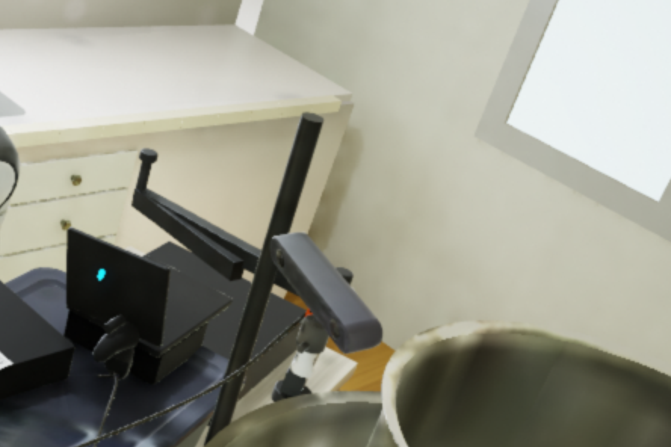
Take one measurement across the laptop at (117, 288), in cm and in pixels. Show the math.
Real size: about 24.5 cm
Opposite edges: (66, 262), (196, 329)
Size in the image = sqrt((196 - 66)^2 + (329 - 262)^2) = 146 px
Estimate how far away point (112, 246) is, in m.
1.598
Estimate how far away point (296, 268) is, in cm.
99.8
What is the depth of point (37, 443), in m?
1.545
